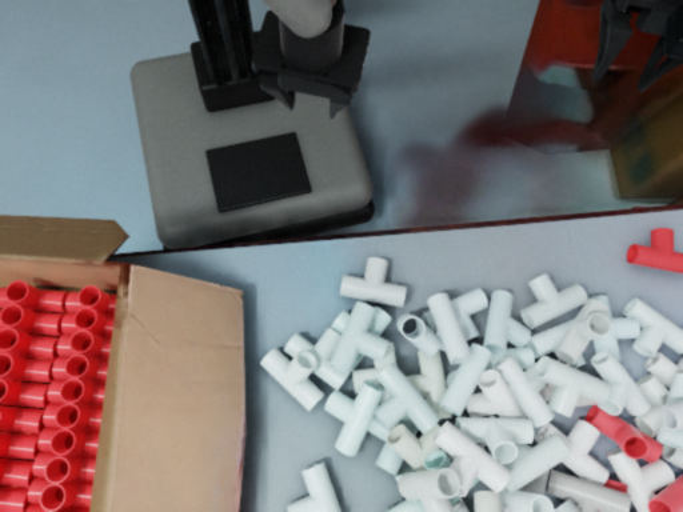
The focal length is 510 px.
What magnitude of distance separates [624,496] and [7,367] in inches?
25.08

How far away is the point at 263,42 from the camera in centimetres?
48.1

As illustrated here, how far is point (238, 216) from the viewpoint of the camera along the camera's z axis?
3.515 feet

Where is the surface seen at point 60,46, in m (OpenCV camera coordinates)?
(-0.769, -0.576, 1.409)

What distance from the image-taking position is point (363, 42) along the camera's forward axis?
486 millimetres

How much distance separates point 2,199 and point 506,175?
4.162ft

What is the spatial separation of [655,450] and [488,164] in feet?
3.084

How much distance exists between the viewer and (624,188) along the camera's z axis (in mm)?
1321

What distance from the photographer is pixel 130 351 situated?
1.509 feet

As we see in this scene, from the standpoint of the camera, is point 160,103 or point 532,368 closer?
point 532,368

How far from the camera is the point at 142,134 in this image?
1133 millimetres

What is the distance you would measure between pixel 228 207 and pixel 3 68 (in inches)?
33.17

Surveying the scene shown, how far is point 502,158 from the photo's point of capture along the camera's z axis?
4.480 ft

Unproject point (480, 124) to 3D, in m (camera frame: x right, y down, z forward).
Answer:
(0.378, -0.357, 1.395)

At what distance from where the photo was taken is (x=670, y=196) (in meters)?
1.337

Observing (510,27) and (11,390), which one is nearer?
(11,390)

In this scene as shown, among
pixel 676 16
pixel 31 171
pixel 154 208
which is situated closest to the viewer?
pixel 676 16
